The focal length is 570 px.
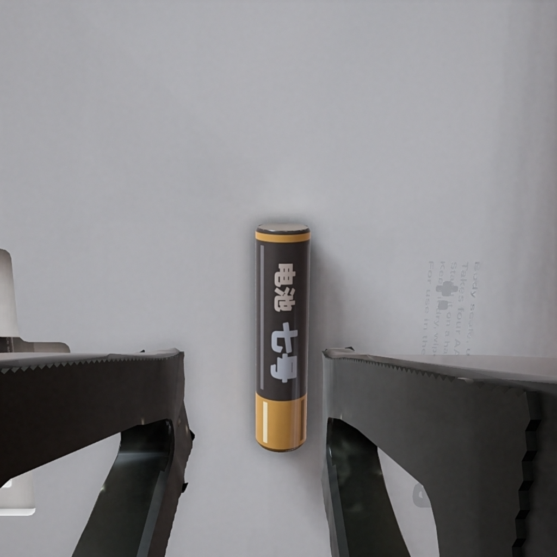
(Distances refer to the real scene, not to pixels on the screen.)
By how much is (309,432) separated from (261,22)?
0.266ft

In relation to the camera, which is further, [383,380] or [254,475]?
[254,475]

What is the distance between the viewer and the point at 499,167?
0.109 meters

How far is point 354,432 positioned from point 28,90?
82mm

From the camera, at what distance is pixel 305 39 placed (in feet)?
0.336

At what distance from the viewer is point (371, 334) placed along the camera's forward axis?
0.116 meters

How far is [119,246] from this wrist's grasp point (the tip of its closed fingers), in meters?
0.040

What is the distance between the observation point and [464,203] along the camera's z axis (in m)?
0.110

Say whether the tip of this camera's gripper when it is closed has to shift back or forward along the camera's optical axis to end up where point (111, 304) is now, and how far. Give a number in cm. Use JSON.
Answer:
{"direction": "forward", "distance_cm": 2.1}

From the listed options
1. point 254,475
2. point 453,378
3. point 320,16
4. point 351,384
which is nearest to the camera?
point 453,378

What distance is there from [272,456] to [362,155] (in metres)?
0.065

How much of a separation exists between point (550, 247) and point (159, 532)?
9.1 cm

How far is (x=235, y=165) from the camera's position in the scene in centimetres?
10.7

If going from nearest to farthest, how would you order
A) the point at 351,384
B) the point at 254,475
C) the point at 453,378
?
the point at 453,378 → the point at 351,384 → the point at 254,475

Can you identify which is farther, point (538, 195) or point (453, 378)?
point (538, 195)

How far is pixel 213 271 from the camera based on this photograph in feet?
0.368

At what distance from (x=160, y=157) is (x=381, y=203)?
0.043 meters

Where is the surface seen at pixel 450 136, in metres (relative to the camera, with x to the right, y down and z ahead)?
(0.032, -0.027, 0.107)

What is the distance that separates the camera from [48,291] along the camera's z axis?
4.42 inches

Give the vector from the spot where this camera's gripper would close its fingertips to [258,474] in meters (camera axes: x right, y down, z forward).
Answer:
(0.000, 0.024, 0.031)

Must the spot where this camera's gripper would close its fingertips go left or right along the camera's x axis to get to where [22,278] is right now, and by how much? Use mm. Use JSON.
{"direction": "left", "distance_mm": 46}

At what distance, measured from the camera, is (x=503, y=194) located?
0.110m

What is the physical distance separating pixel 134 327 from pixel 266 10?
0.065 metres

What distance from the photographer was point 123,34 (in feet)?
0.333

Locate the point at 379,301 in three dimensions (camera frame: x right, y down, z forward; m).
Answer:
(0.020, 0.005, 0.114)

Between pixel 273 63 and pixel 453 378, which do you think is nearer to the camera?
pixel 453 378

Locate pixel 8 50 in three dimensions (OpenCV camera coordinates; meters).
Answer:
(-0.048, -0.041, 0.102)
